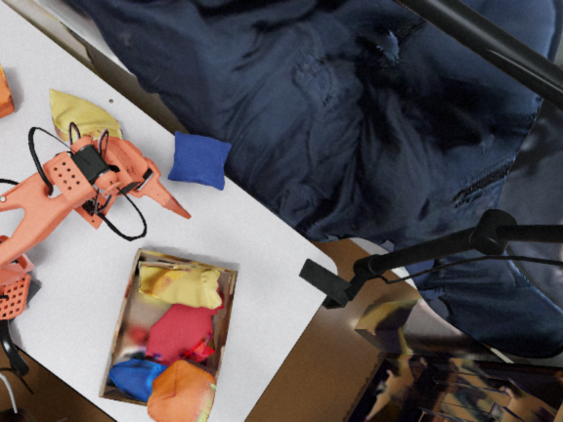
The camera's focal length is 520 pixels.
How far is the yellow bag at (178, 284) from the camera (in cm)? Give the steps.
True span ≈ 11.6 cm
Endpoints: (139, 280), (218, 289)
Apparent span = √((218 - 139)² + (289 - 280)²) = 80 px
Distance = focal length · true span / apparent span = 520 · 11.6 / 80 = 75.4 cm
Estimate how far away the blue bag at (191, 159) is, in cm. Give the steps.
True span ≈ 8.2 cm
Endpoints: (174, 156), (223, 165)
Apparent span = √((223 - 174)² + (165 - 156)²) = 50 px
Distance = focal length · true span / apparent span = 520 · 8.2 / 50 = 85.3 cm
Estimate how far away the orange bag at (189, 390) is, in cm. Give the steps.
True span ≈ 8.8 cm
Endpoints: (152, 390), (215, 390)
Apparent span = 215 - 152 = 63 px
Distance = focal length · true span / apparent span = 520 · 8.8 / 63 = 72.6 cm
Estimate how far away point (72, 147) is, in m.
0.55
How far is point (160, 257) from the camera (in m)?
0.77
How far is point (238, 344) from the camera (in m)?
0.82
